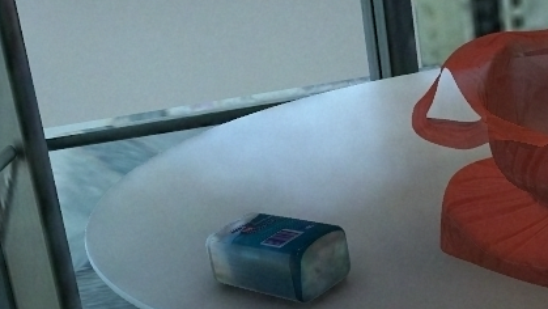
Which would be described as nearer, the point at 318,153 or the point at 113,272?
the point at 113,272

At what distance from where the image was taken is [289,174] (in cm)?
89.9

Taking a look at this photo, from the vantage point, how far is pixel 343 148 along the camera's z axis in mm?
965

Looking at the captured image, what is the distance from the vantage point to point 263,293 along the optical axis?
24.24 inches

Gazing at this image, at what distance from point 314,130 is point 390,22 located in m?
0.85

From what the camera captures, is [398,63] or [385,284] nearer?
[385,284]

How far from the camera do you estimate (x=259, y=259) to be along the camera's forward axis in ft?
1.96

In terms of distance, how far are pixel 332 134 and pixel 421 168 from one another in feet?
0.68

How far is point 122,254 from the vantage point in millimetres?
743

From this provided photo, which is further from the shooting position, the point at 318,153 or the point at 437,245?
the point at 318,153

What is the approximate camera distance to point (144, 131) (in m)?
1.96

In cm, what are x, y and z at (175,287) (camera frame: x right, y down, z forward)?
(-7.5, 10.1, 65.3)

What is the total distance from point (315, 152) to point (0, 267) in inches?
53.36

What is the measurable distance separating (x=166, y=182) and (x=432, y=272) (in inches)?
16.34

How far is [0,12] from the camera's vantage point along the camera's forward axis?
5.896 ft

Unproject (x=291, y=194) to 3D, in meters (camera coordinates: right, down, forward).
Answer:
(0.016, 0.039, 0.832)

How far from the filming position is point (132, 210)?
86.7 cm
